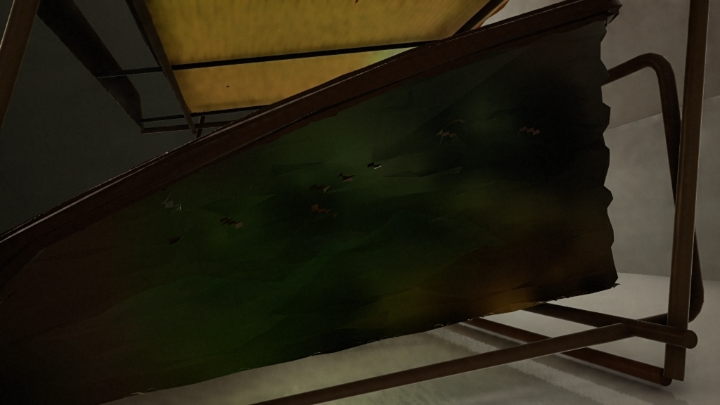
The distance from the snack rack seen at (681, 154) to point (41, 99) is 86.7 cm.
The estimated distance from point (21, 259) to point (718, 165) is 32.7 cm.
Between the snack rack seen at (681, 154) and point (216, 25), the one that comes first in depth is the snack rack seen at (681, 154).
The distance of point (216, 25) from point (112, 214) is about 14.3 cm.
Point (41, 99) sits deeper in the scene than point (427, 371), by 61.6 cm.
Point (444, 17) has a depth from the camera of 28.0 cm.
